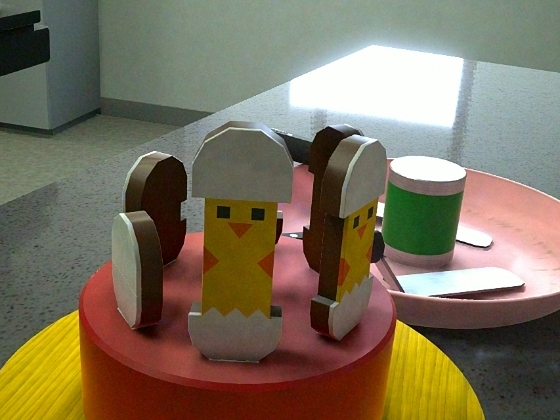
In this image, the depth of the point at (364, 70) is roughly 106.7 cm.
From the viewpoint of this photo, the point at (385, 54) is 119.6 cm away.
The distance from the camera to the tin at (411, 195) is 45.0 cm.
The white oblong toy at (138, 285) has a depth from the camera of 21.3 cm.
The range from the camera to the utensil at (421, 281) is 44.0 cm.
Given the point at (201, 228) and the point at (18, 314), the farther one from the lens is the point at (201, 228).
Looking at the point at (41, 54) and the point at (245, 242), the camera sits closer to the point at (245, 242).
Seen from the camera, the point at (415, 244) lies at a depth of 46.0 cm.
